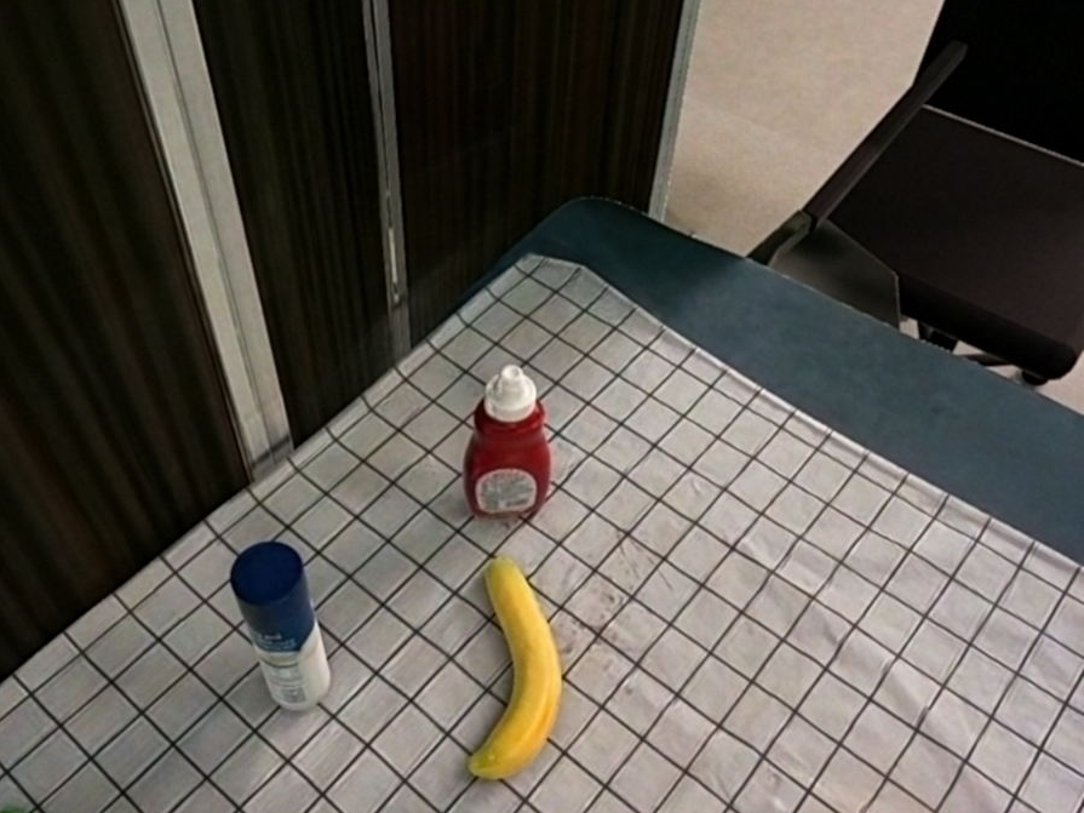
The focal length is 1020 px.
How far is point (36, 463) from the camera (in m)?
0.801
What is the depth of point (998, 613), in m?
0.833
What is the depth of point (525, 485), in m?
0.852
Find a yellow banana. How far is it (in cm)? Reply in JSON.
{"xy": [529, 641], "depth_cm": 78.8}
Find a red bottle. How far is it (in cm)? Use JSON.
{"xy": [509, 462], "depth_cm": 82.3}
